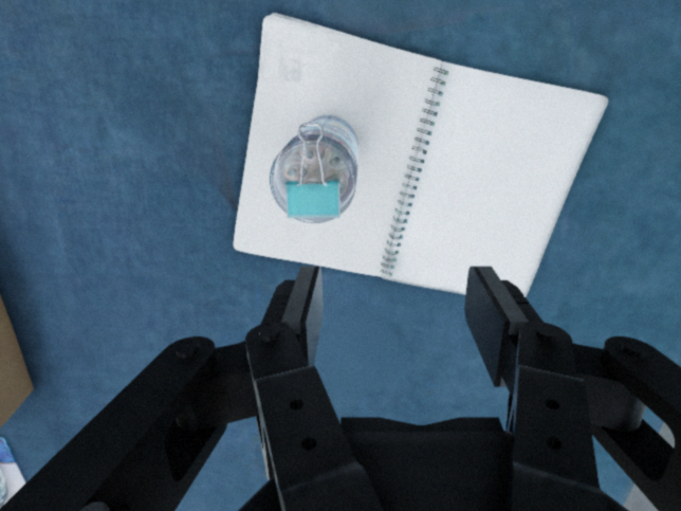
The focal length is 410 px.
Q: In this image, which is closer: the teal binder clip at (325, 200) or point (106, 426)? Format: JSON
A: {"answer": "point (106, 426)"}
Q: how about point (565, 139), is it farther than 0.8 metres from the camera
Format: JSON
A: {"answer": false}
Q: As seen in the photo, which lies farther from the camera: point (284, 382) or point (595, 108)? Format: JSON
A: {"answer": "point (595, 108)"}
